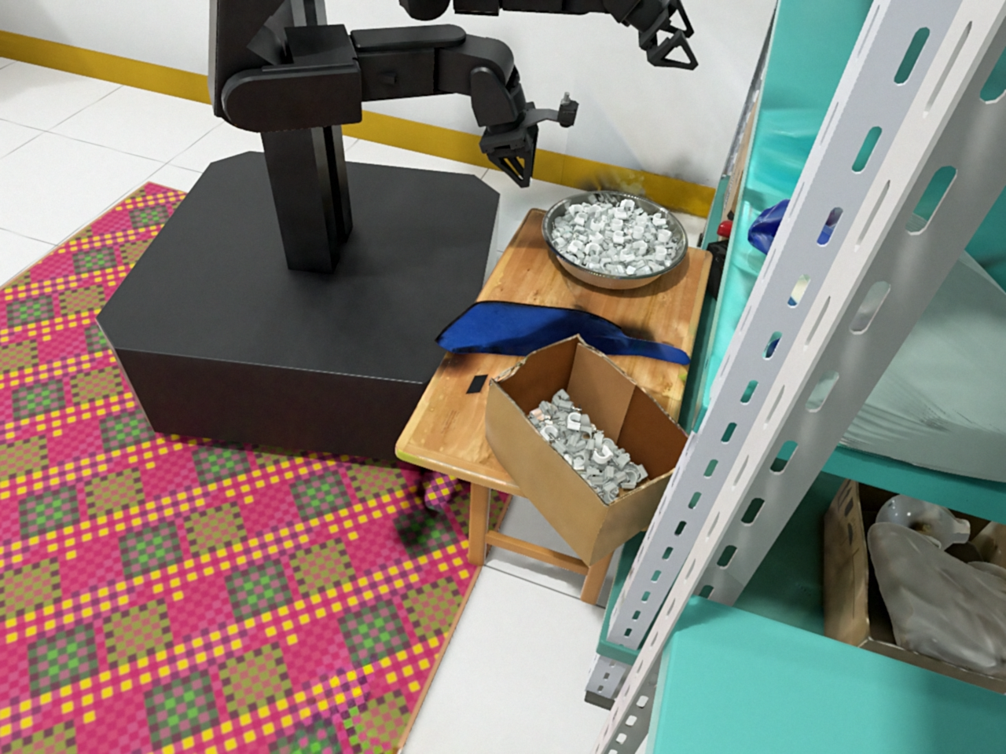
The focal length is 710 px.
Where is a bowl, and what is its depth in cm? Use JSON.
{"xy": [584, 275], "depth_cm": 115.1}
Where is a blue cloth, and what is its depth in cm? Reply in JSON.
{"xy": [518, 325], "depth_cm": 109.3}
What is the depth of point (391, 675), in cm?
103.2
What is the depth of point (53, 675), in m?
1.004
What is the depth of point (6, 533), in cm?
114.9
